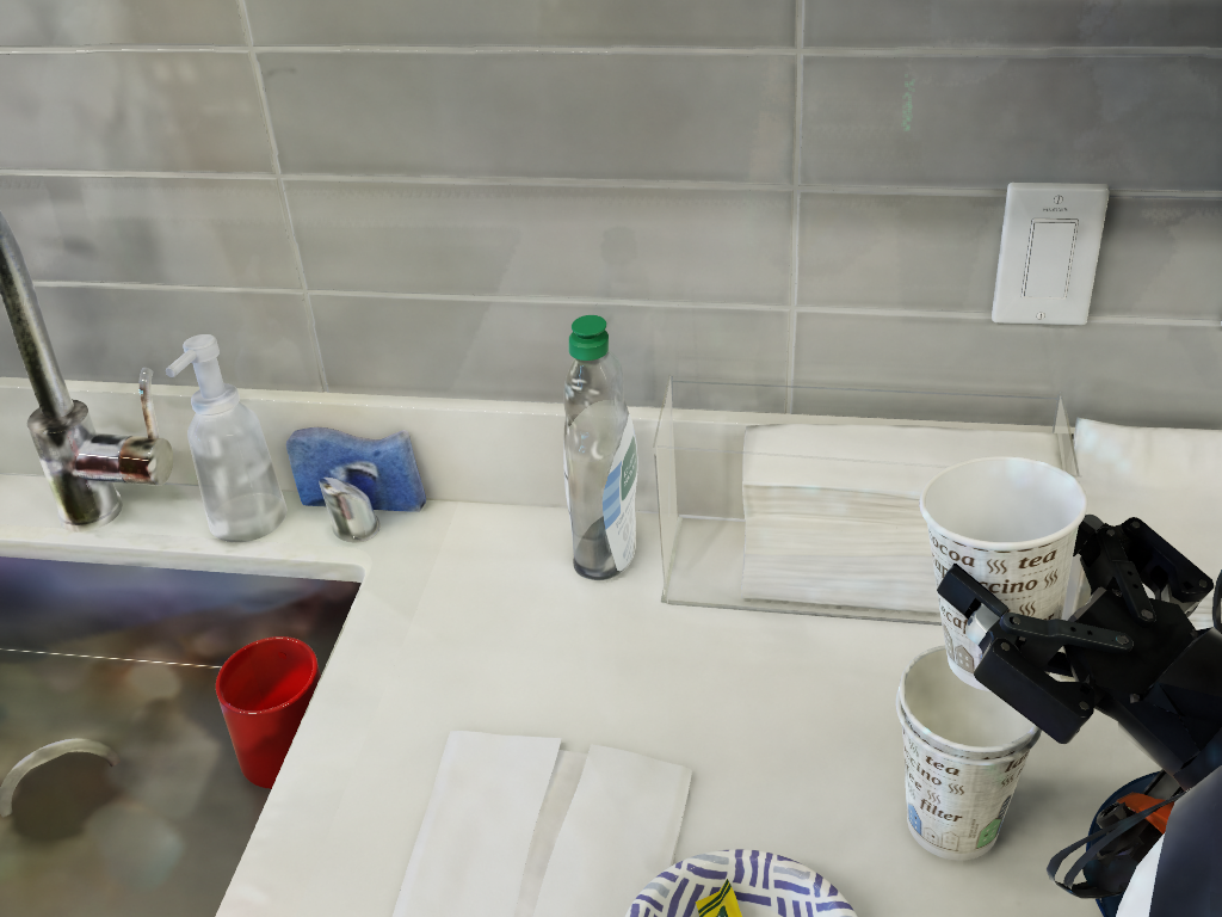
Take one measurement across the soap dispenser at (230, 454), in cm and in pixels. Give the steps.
True size ≈ 19.0 cm
Endpoints: (197, 335), (254, 539)
Size in pixels = √((254 - 197)² + (539 - 335)²) = 212 px
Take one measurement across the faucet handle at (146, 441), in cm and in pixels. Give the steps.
True size ≈ 10.1 cm
Endpoints: (146, 367), (146, 484)
Size in pixels = 484 - 367 = 117 px
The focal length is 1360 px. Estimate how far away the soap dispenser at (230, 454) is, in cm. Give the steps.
Depth = focal length × true size / size in pixels = 1360 × 19.0 / 212 = 121.9 cm
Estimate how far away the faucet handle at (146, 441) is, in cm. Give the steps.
Depth = focal length × true size / size in pixels = 1360 × 10.1 / 117 = 117.4 cm
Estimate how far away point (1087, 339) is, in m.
1.044
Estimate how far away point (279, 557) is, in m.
1.181
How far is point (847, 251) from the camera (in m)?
1.032
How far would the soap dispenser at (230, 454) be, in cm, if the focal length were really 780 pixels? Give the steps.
Depth = focal length × true size / size in pixels = 780 × 19.0 / 212 = 69.9 cm
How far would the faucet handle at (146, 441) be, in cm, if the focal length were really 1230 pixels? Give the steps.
Depth = focal length × true size / size in pixels = 1230 × 10.1 / 117 = 106.2 cm
